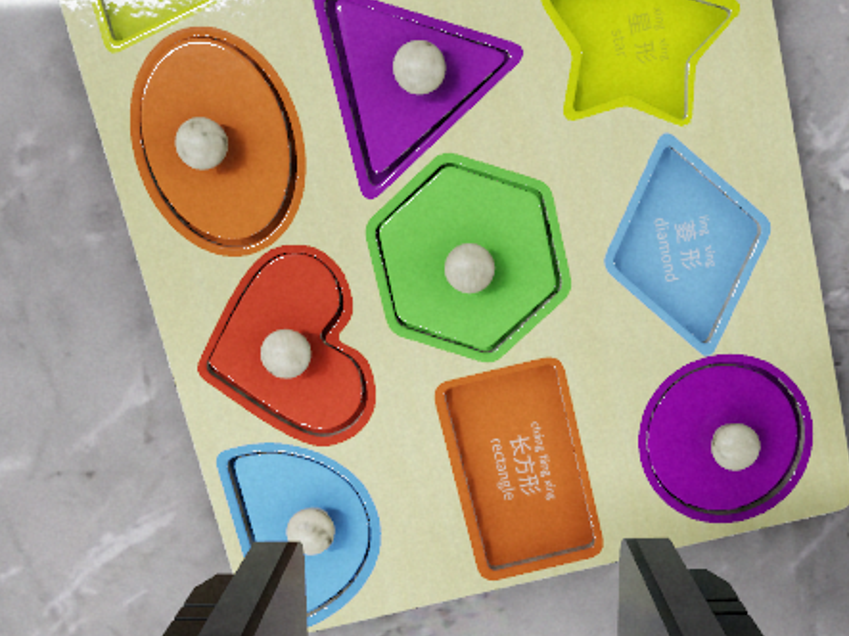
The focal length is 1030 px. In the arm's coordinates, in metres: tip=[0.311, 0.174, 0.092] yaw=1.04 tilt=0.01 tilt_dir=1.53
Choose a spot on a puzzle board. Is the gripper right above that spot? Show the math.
Puzzle board: at (570, 110)
Going straight down, the gripper lands at: (460, 397)
Error right in the picture ~ 0.029 m
Error up in the picture ~ 0.079 m
Picture right, in the arm's axes = (cos(yaw), sin(yaw)) = (cos(1.04), sin(1.04)) = (0.506, 0.862)
Picture up, in the arm's axes = (-sin(yaw), cos(yaw)) = (-0.862, 0.506)
Move = error right * picture right + error up * picture up = 0.029 * (0.506, 0.862) + 0.079 * (-0.862, 0.506) = (-0.053, 0.065) m
Target = tip + move = (0.311, 0.174) + (-0.053, 0.065) = (0.258, 0.239) m
Length of the move = sqrt((-0.053)**2 + 0.065**2) = 0.084 m
Lined up (within 0.02 m)? 0.084 >= 0.02, so no
